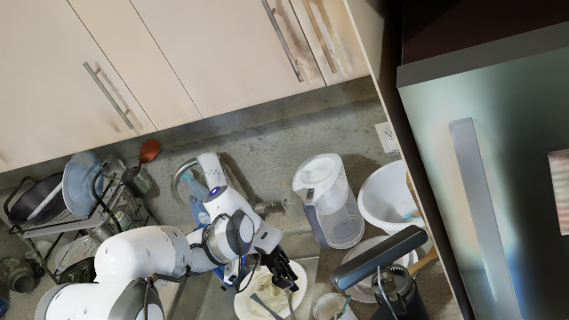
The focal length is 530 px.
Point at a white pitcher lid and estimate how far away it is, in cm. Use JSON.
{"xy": [312, 172], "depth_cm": 156.8}
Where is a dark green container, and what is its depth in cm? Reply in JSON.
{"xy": [16, 264], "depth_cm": 215.4}
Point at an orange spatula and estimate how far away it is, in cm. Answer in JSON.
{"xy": [147, 148], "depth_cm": 182.5}
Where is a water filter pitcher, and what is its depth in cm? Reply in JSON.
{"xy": [337, 220], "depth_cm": 154.0}
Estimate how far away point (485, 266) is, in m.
0.718
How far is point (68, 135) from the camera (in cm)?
147.8
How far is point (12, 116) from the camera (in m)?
1.469
